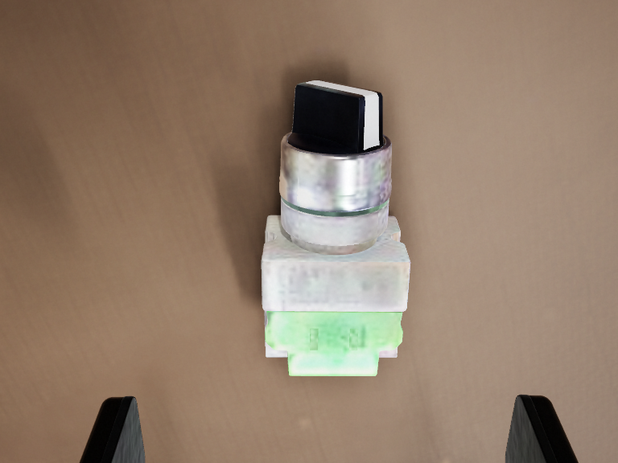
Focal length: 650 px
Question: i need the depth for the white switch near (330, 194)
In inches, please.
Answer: Approximately 6.0 inches.

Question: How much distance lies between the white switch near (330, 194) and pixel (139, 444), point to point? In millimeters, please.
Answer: Approximately 69 millimeters.

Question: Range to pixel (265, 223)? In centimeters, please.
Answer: Approximately 18.8 centimeters.

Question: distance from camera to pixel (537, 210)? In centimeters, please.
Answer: Approximately 18.8 centimeters.

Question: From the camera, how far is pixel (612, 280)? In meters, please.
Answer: Approximately 0.199 meters.

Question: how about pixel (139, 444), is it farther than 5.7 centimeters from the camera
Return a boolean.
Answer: True

